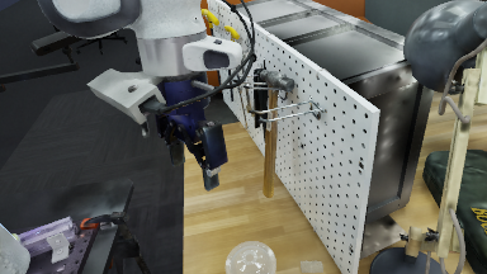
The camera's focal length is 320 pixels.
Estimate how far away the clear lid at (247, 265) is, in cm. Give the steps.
Actual size ≈ 9.1 cm
Edge pixels: (226, 265), (276, 265)
Apparent size = 276 − 226 = 50 px
Distance from the camera = focal length × actual size ÷ apparent size = 320 × 9.1 ÷ 50 = 58.2 cm
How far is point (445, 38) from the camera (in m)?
0.472
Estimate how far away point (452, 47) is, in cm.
46.7
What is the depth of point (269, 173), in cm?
73.6
